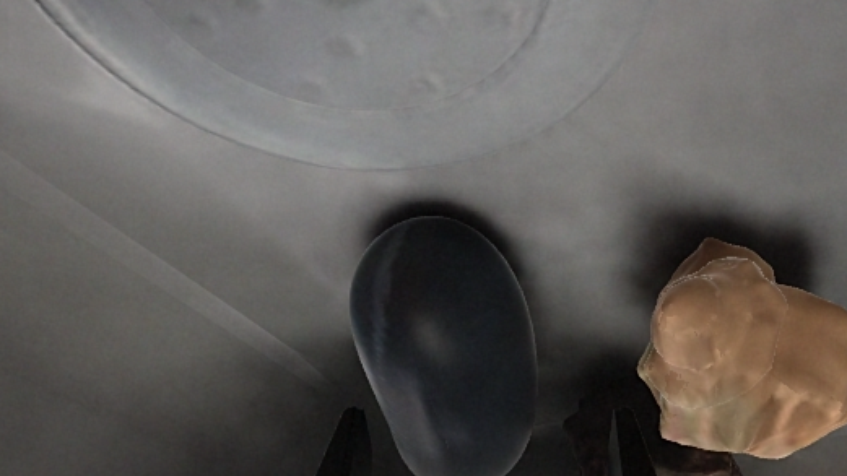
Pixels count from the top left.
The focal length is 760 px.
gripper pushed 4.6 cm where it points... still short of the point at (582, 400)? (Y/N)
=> N.
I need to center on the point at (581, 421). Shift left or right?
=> right
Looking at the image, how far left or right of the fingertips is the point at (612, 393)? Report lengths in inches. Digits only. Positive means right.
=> 0.9
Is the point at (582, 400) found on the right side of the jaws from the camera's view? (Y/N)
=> Y.
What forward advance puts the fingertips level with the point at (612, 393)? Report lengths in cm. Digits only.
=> 1.7
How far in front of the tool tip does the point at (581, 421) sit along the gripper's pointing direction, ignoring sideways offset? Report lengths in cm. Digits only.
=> 1.1
